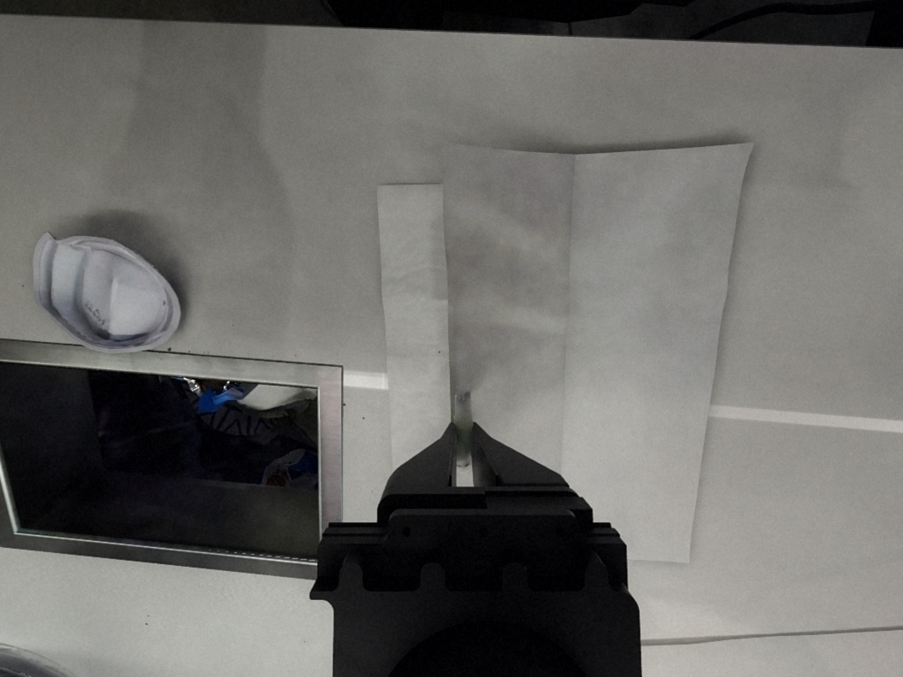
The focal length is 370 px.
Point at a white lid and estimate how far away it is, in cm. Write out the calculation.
Position in the image: (118, 283)
Opposite edges: (32, 287), (179, 302)
Size in the image = sqrt((179 - 32)^2 + (302 - 287)^2) = 148 px
Real size: about 9.5 cm
Distance = focal length * real size / size in the image = 370 * 9.5 / 148 = 23.8 cm
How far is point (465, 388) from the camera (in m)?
0.188
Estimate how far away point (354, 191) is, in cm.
22.7
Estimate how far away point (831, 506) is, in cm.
25.8
